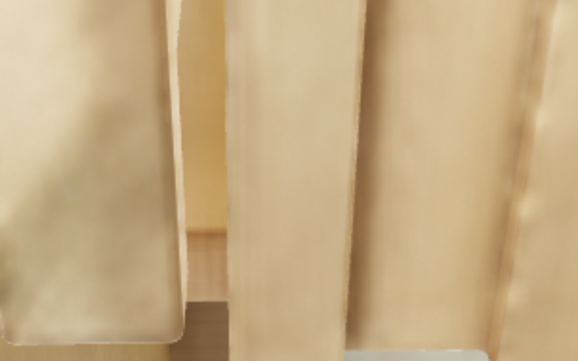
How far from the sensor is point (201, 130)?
0.214m

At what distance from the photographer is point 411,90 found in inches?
6.18

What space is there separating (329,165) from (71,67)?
3.9 centimetres

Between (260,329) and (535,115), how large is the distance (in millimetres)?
52

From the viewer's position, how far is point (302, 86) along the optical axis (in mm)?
148

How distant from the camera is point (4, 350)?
1.093 ft

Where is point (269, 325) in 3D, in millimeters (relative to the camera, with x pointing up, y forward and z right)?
(-22, 169, -3)

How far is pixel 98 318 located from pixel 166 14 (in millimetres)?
46

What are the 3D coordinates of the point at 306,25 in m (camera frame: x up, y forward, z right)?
(0.020, 0.144, 0.002)

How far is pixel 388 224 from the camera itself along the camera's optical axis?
169 millimetres

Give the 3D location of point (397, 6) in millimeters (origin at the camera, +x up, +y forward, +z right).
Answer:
(23, 151, 14)

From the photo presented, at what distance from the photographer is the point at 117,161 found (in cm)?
14.1

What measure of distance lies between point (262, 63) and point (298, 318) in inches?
1.68

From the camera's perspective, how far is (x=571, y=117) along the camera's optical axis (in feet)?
0.499

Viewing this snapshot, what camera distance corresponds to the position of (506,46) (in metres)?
0.154

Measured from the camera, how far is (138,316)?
15.5cm
